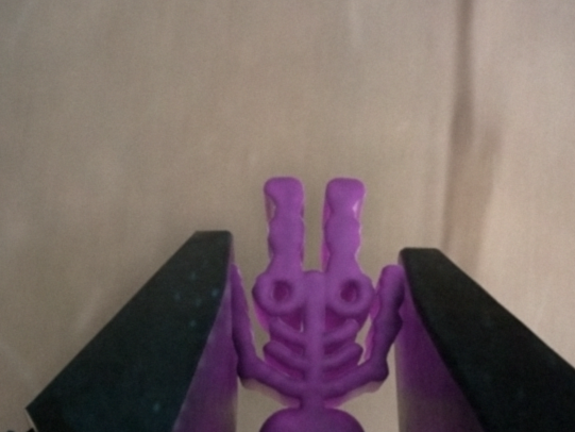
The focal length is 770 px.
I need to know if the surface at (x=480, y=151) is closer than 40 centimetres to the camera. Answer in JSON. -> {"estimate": true}
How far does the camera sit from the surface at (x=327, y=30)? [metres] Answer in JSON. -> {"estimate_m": 0.129}
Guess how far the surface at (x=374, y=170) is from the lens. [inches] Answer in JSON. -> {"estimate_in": 5.2}
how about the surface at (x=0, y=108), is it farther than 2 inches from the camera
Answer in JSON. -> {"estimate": true}
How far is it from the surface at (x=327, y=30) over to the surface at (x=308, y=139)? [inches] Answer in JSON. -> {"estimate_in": 0.8}
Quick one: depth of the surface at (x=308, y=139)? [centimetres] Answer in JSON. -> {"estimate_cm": 12.6}
